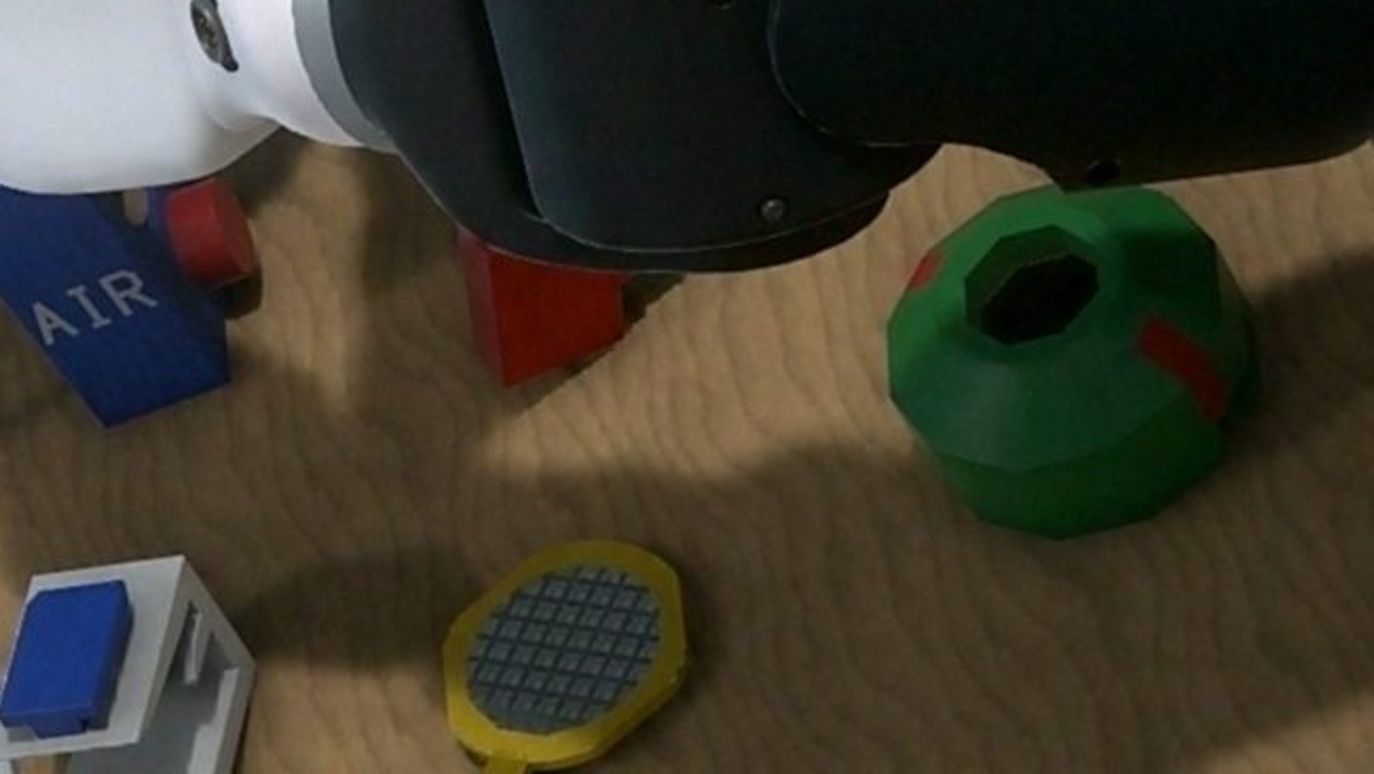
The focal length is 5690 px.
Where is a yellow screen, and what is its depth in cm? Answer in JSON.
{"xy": [556, 610], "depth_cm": 104.5}
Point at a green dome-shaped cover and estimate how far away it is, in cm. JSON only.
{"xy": [1013, 432], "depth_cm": 99.6}
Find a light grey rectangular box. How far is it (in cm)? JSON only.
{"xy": [149, 701], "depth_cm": 103.0}
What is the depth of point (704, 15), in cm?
83.8
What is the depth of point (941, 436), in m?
1.005
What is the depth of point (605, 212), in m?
0.857
